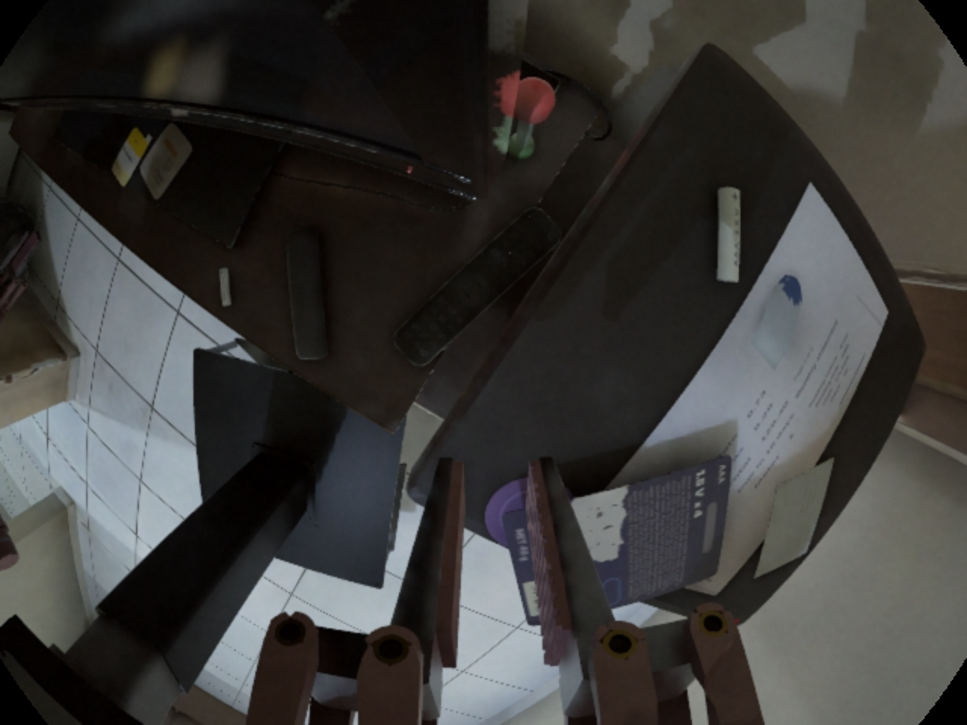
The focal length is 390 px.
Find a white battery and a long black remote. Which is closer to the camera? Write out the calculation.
White battery: pixel (727, 262), depth ~ 14.6 cm
Long black remote: pixel (481, 280), depth ~ 36.2 cm
Compare the depths: 14.6 < 36.2
Closer: white battery
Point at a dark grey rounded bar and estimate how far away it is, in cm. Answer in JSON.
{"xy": [307, 266], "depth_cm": 36.0}
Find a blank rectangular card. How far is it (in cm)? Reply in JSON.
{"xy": [792, 524], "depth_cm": 18.7}
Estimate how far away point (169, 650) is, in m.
0.289
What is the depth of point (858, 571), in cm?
62.5
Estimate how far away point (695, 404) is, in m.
0.167
